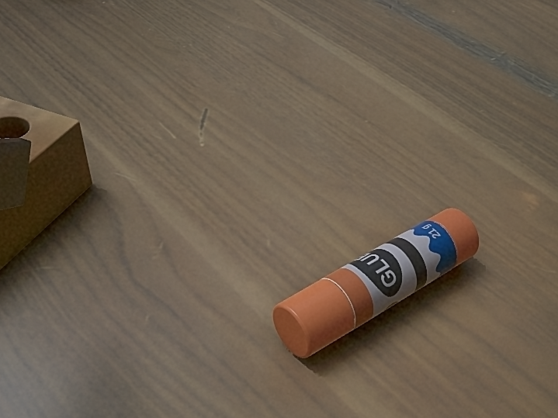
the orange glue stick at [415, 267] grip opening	2.6cm
